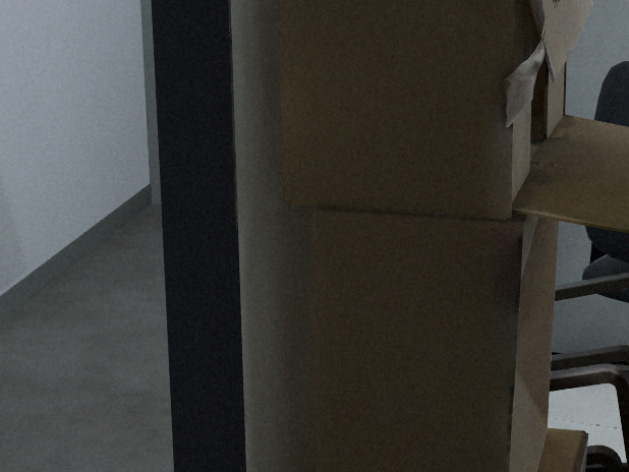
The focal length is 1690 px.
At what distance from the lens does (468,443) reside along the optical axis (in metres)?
2.290

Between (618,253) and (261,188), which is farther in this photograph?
(618,253)

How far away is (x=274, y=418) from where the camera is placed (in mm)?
2491

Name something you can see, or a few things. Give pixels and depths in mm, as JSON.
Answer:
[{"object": "chair", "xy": [586, 359], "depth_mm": 3491}]

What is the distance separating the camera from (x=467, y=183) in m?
2.181

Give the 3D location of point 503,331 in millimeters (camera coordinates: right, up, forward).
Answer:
(249, -125, 2227)

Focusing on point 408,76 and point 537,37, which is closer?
point 408,76

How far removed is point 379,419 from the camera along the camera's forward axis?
2314mm

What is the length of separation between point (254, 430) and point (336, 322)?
23.0cm

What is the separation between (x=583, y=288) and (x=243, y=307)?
4.261 feet

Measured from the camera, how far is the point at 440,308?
2240mm

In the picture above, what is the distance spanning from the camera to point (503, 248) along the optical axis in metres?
2.193

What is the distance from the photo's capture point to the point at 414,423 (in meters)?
2.302

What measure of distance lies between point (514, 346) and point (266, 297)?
15.02 inches

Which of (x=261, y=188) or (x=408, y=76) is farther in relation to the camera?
(x=261, y=188)

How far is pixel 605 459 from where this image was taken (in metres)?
3.015

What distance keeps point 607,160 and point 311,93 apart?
482 millimetres

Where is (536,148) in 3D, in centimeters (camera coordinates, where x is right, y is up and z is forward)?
(32.5, 12.9, 246.9)
